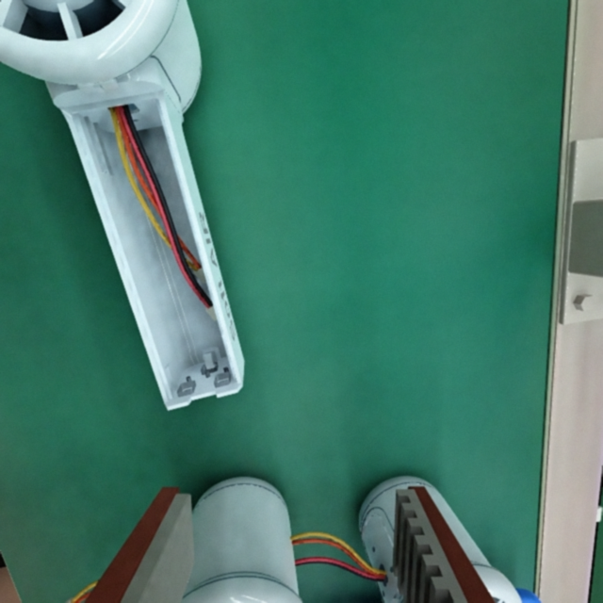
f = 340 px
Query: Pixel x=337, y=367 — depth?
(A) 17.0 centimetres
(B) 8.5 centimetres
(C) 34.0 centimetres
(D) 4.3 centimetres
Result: (A)
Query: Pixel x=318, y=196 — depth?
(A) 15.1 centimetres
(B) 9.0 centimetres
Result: (A)
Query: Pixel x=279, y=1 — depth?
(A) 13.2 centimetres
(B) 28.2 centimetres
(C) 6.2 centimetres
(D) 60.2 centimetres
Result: (A)
